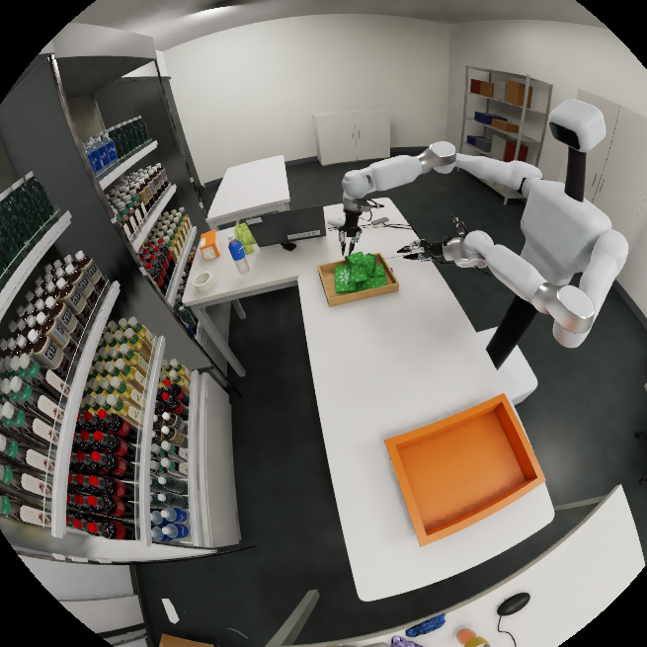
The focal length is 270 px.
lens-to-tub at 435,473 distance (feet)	2
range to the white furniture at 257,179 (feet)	7
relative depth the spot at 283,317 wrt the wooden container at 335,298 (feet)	3
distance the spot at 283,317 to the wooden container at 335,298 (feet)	4
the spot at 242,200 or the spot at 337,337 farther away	spot at 242,200
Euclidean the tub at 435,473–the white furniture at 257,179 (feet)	8
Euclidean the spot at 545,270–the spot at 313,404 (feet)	4
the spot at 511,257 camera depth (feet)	2
